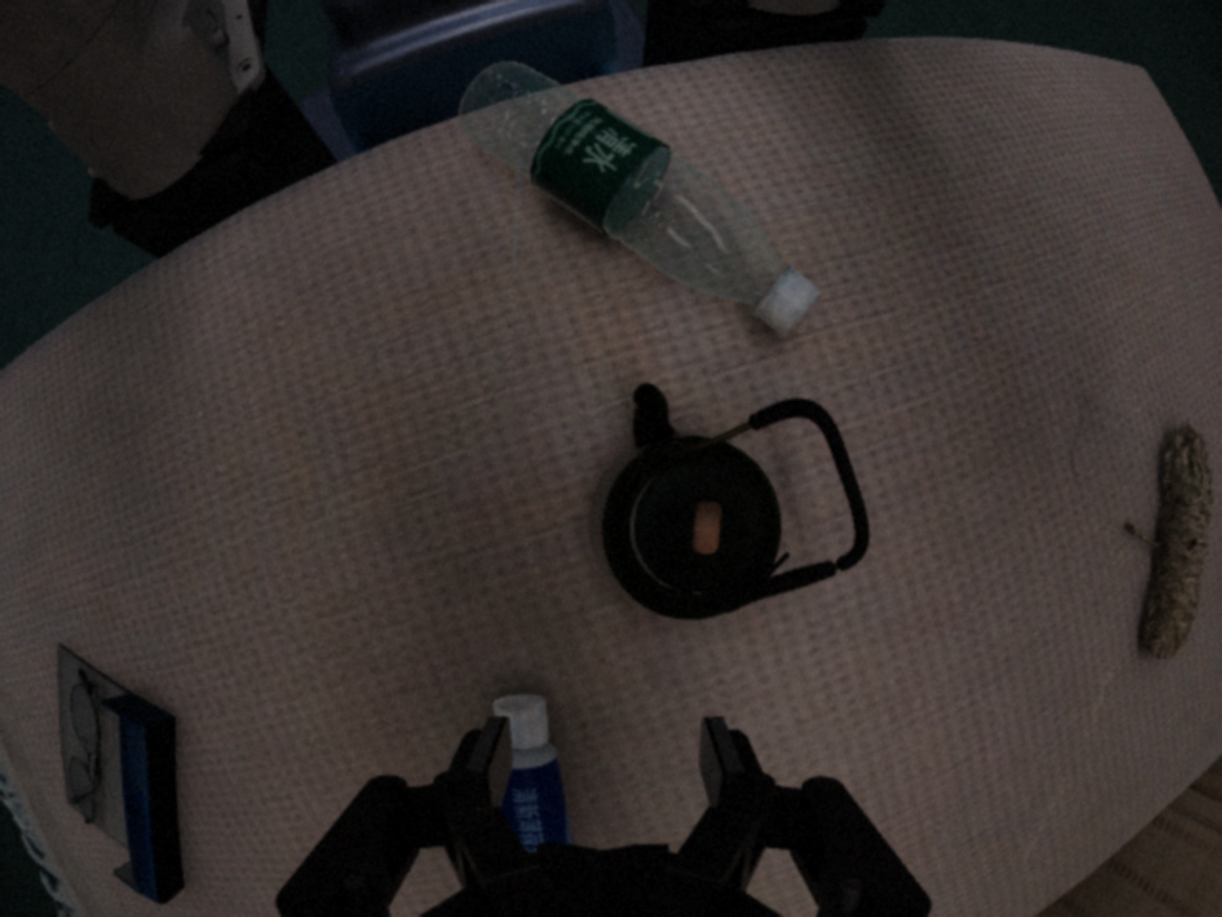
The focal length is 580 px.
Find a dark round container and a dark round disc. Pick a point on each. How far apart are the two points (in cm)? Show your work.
Dark round container: at (615, 524), depth ≈ 25.9 cm
Dark round disc: at (701, 511), depth ≈ 24.4 cm
Offset in the image plane ≈ 3.7 cm
Depth offset = 25.9 - 24.4 = 1.5 cm
Straight-line distance = sqrt(offset in the image plane^2 + depth offset^2) = sqrt(3.7^2 + 1.5^2) = 4.0 cm
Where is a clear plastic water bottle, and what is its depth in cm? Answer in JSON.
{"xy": [592, 146], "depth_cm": 26.8}
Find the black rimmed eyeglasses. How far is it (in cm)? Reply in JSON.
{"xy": [83, 711], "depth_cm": 28.2}
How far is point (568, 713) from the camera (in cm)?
30.6
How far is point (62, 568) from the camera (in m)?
0.304
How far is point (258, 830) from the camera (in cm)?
29.4
